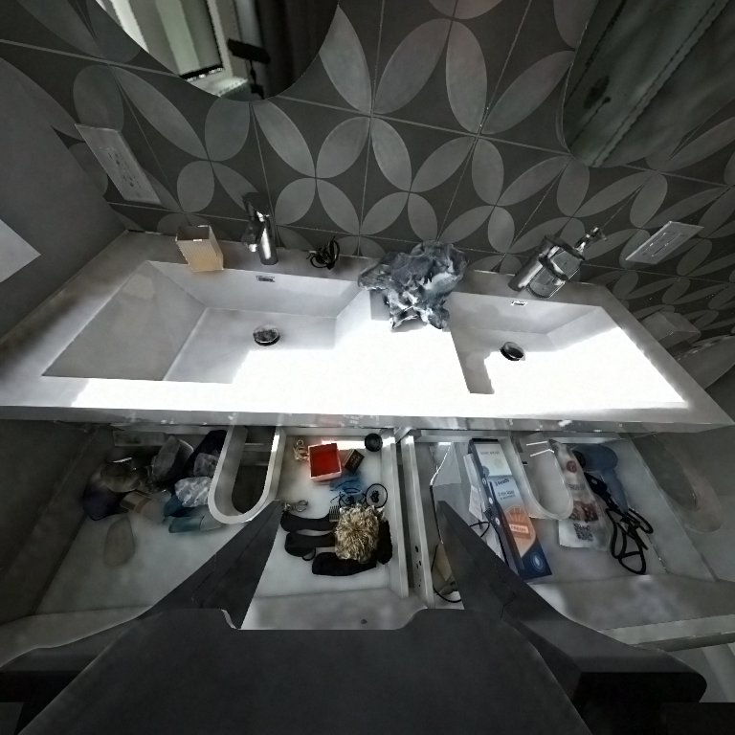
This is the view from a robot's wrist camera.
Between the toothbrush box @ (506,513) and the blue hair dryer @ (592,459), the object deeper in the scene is the blue hair dryer.
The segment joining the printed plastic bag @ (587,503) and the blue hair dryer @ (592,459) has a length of 13.5 cm.
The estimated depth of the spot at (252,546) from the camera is 9.3 cm.
